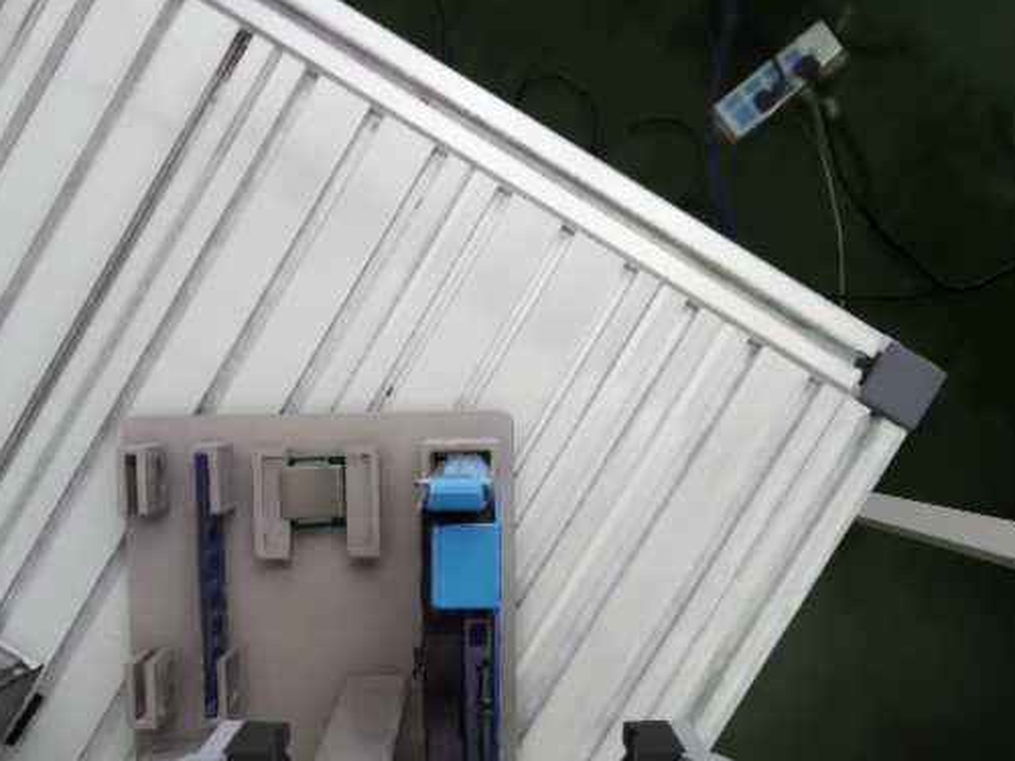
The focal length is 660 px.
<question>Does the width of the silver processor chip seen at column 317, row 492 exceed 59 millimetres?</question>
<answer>nope</answer>
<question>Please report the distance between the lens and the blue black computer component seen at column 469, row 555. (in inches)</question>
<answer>Roughly 8.0 inches from the viewpoint.</answer>
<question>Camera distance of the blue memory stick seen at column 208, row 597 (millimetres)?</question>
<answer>I'd estimate 331 millimetres.</answer>
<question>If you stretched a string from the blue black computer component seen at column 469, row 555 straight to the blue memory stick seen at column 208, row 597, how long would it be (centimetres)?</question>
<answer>I'd say 19.0 centimetres.</answer>
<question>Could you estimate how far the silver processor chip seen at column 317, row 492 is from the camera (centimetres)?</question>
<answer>The silver processor chip seen at column 317, row 492 sits about 34.1 centimetres away.</answer>
